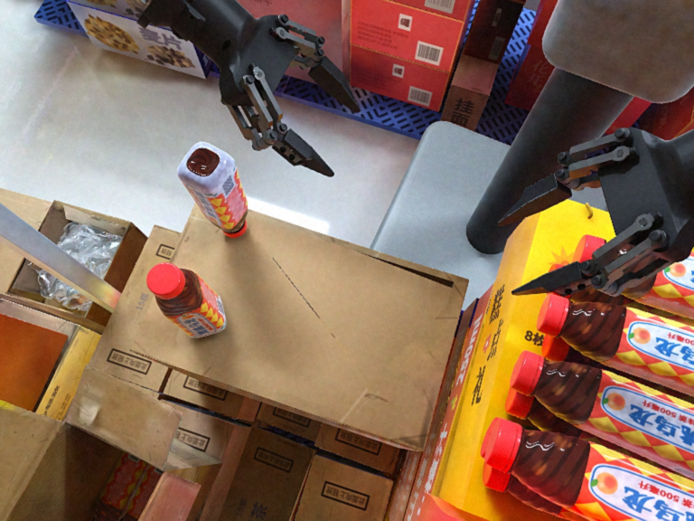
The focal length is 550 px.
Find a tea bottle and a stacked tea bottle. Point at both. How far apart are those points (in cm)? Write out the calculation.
Tea bottle: pixel (195, 169), depth ≈ 66.1 cm
Stacked tea bottle: pixel (615, 327), depth ≈ 50.0 cm
Gap across the image ≈ 46.2 cm
Depth gap = 66.1 − 50.0 = 16.1 cm
Straight-line distance = √(gap across the image² + depth gap²) = √(46.2² + 16.1²) = 48.9 cm
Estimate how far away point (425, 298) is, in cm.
82.5
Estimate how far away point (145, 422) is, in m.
0.779
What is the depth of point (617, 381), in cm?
48.5
